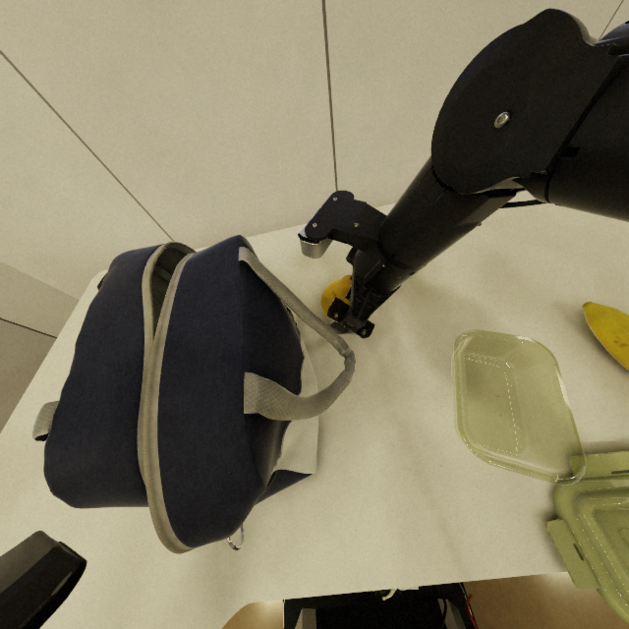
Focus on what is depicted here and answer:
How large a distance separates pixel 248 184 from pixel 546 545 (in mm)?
644

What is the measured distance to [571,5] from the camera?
28.3cm

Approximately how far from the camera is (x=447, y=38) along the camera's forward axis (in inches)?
11.61

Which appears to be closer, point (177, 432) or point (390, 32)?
point (177, 432)

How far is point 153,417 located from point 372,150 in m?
0.511

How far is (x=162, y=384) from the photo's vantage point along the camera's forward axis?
0.117 metres

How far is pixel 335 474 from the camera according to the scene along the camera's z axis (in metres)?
0.245

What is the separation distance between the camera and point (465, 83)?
100 mm

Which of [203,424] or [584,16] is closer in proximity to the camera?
[203,424]

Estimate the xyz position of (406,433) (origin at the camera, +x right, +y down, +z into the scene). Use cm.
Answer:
(11.3, 14.7, 25.3)

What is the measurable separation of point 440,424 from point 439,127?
0.946ft

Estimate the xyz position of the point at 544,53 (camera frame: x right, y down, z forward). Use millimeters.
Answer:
(85, -97, 77)

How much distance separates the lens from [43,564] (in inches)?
1.19

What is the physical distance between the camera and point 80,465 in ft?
0.367

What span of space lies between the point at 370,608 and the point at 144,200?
3.842 feet

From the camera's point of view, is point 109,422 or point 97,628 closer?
point 109,422

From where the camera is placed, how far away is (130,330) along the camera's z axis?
145mm
